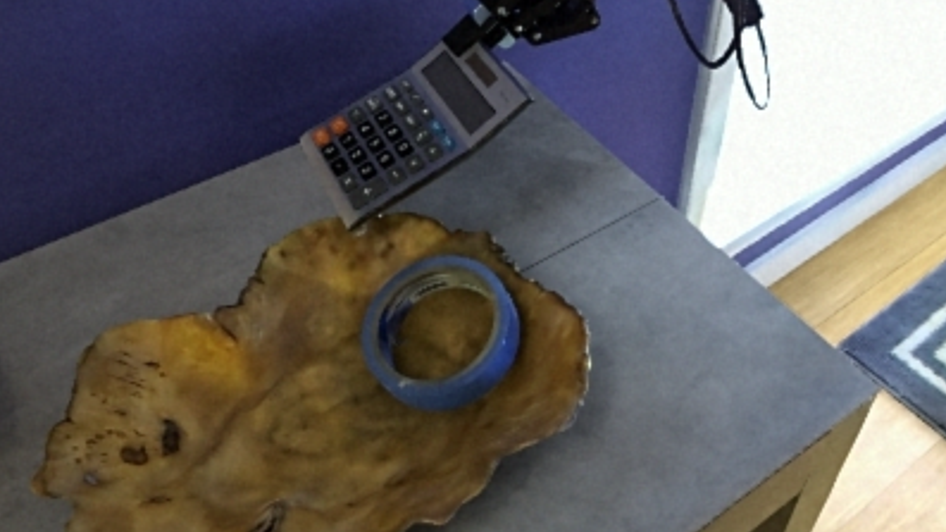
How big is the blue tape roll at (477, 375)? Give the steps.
Physical size ≈ 9.5 cm
Opposite edges: (386, 388), (498, 276)
Size in the image = √((498 − 386)² + (388 − 276)²) = 158 px
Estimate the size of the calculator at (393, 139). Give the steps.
Physical size ≈ 14.3 cm
Opposite edges: (324, 187), (504, 66)
Size in the image = √((504 − 324)² + (187 − 66)²) = 217 px
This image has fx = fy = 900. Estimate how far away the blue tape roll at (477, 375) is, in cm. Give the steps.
Depth = focal length × physical size ÷ size in the image = 900 × 9.5 ÷ 158 = 54.1 cm
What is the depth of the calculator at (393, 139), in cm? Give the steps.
Depth = focal length × physical size ÷ size in the image = 900 × 14.3 ÷ 217 = 59.3 cm
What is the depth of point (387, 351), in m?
0.570
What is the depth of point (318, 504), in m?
0.491
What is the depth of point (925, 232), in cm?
176.4
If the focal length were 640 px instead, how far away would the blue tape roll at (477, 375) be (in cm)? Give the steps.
Depth = focal length × physical size ÷ size in the image = 640 × 9.5 ÷ 158 = 38.5 cm
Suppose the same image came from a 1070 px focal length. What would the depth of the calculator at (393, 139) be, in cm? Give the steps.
Depth = focal length × physical size ÷ size in the image = 1070 × 14.3 ÷ 217 = 70.5 cm
